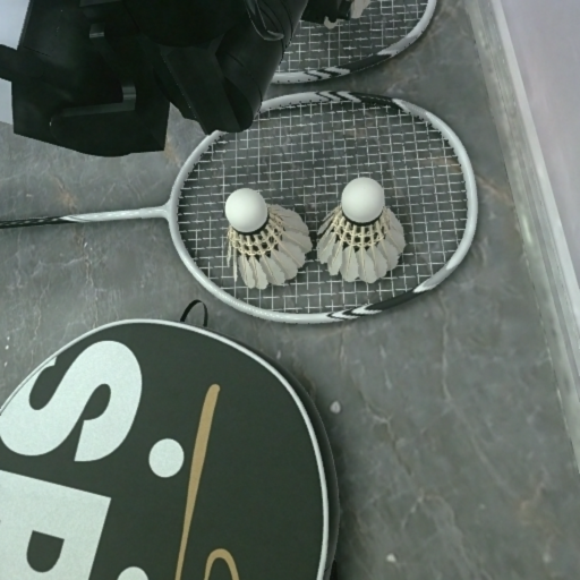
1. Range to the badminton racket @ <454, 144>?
Approx. 355mm.
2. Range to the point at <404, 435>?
Approx. 308mm.
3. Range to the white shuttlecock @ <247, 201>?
Approx. 275mm.
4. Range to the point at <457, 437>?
Approx. 304mm.
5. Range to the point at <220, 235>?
Approx. 371mm.
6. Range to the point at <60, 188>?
Approx. 406mm.
